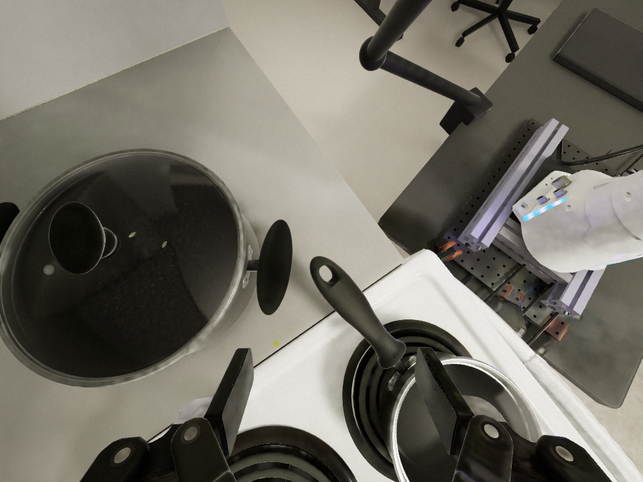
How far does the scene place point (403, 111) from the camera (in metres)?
1.551

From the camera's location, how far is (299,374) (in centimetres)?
31.0

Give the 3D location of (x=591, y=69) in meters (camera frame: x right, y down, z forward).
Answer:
(0.746, -0.474, 0.652)

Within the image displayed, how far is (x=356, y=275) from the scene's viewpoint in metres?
0.341

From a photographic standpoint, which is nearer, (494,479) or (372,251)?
(494,479)

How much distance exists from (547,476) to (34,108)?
0.705 m

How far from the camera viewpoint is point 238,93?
41.9 cm

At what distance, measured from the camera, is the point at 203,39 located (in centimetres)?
45.0

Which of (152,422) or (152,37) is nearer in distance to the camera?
(152,422)

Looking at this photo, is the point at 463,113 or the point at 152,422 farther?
the point at 463,113

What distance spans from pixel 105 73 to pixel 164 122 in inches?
5.92

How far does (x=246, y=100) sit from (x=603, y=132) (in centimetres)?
90.6

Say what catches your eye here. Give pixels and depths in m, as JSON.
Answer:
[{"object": "dark rectangular slab", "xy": [617, 48], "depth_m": 0.675}, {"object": "saucepan", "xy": [365, 322], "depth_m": 0.232}, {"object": "glass lid", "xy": [161, 257], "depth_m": 0.209}]

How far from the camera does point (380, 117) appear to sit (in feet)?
5.031

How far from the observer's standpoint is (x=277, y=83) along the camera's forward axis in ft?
5.185

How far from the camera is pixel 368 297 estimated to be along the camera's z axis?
1.090 feet

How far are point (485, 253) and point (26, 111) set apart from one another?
900mm

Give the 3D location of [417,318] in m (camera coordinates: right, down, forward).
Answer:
(0.136, 0.109, 0.332)
